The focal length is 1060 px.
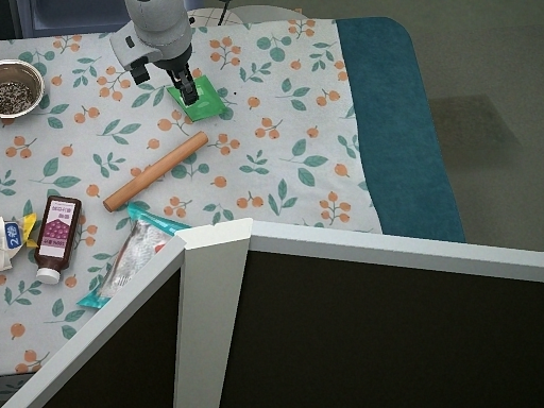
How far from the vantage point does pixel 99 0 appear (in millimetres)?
2310

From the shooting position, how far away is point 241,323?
1.034 m

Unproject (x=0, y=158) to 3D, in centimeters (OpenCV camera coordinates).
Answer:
(-51.5, -8.6, 201.3)

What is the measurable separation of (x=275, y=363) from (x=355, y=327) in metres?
0.142

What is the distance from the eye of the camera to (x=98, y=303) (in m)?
1.881

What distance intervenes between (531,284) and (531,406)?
337 millimetres

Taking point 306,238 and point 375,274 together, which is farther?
point 375,274

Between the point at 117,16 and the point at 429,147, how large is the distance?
0.767m

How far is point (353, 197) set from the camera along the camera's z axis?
6.720 feet

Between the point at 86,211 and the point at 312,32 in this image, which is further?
the point at 312,32

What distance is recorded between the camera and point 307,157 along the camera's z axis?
2.080 meters

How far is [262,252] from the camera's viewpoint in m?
0.888

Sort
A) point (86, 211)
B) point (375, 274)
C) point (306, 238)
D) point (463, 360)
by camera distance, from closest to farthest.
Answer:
point (306, 238) → point (375, 274) → point (463, 360) → point (86, 211)

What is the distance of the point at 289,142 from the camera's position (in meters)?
2.092

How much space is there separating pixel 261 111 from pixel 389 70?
0.290m

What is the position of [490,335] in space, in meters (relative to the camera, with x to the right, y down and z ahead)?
(0.209, 0.126, 1.015)

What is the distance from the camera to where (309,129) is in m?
2.111
